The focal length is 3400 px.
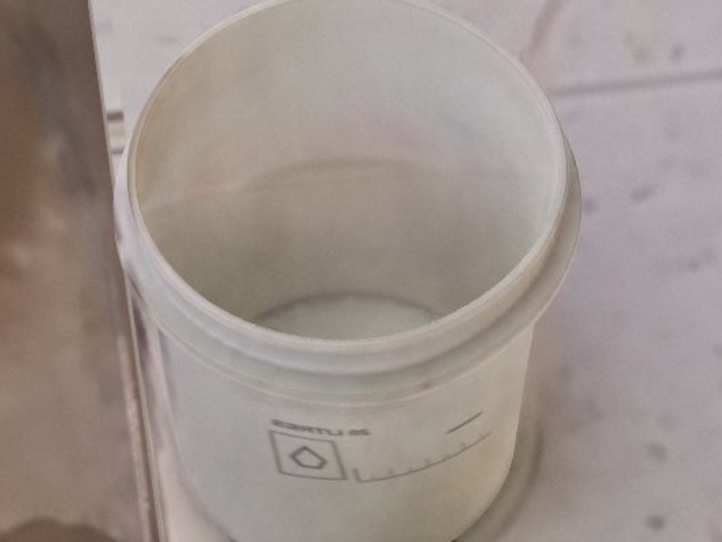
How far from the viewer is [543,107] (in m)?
2.42

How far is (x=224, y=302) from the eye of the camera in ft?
8.81

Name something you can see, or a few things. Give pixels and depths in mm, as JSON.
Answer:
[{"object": "white plastic container", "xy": [329, 137], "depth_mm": 2598}]

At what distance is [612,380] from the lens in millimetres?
2700

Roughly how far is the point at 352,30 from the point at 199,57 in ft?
0.40

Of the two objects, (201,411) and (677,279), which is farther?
(677,279)

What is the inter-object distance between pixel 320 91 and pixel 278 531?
0.33 m

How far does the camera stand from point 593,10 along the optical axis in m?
2.93

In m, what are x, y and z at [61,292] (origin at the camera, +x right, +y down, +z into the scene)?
(-0.251, 0.018, 2.848)

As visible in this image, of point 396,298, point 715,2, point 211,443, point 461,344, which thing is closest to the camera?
point 461,344

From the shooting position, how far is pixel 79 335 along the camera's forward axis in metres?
2.82

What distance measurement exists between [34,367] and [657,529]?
544 millimetres

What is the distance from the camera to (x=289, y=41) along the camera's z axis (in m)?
2.51

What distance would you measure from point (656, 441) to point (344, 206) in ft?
1.00

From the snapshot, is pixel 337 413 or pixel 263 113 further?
pixel 263 113

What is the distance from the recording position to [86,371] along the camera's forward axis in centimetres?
280.0

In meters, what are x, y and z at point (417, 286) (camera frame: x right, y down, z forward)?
(0.045, 0.012, 2.717)

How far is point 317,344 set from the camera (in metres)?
2.30
